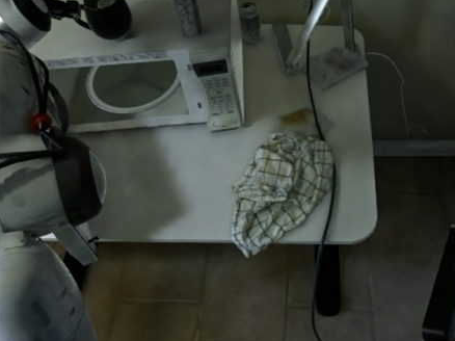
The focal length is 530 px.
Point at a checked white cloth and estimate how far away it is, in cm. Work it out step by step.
Position in the image: (280, 166)
Edges: (238, 247), (315, 139)
Size in pixels = √((315 − 238)² + (247 − 139)²) = 133 px
True size ≈ 35.4 cm
Distance from the camera = focal length × true size ÷ size in pixels = 530 × 35.4 ÷ 133 = 141.1 cm
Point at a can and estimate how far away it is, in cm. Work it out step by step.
Position in the image: (249, 10)
Edges: (248, 3), (252, 41)
Size in pixels = √((252 − 248)² + (41 − 3)²) = 38 px
True size ≈ 12.7 cm
Distance from the camera = focal length × true size ÷ size in pixels = 530 × 12.7 ÷ 38 = 177.1 cm
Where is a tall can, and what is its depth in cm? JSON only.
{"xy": [190, 28], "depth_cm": 130.6}
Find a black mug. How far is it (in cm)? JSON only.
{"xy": [116, 27], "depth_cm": 128.3}
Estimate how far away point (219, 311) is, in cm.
194.3
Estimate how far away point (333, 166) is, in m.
1.42
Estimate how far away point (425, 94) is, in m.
2.13
